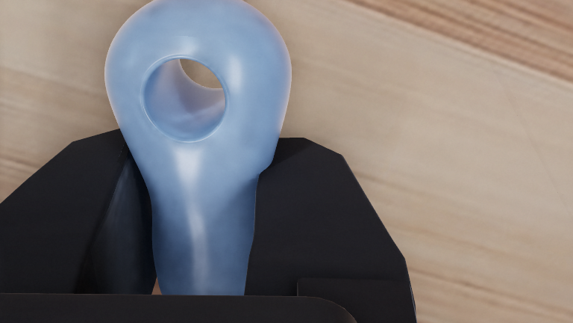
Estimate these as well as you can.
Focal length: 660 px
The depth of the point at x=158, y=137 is 8 cm.
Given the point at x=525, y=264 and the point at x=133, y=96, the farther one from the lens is the point at x=525, y=264.
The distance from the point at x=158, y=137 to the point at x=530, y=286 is 10 cm.
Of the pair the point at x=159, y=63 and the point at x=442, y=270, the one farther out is the point at x=442, y=270.
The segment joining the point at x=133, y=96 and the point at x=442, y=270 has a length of 9 cm.
